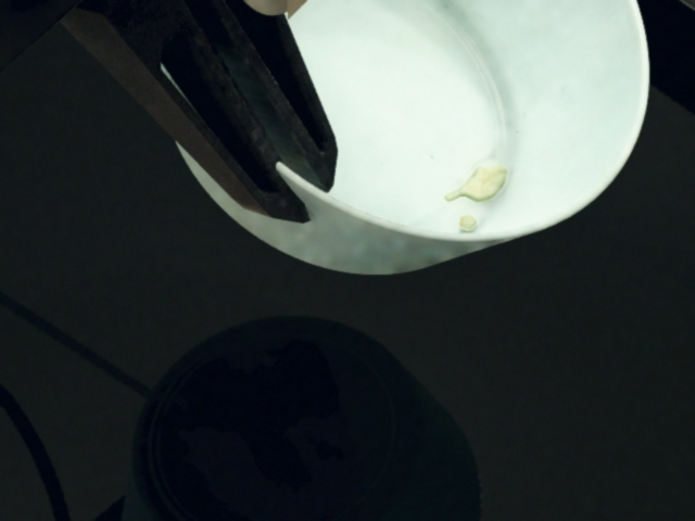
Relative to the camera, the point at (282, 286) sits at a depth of 59 cm.
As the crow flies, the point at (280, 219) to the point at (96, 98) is 16 cm.
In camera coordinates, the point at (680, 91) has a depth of 64 cm.
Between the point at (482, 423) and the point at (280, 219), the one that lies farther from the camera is the point at (482, 423).
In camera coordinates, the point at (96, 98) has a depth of 62 cm.
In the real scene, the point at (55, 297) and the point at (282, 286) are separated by 6 cm, point to point.
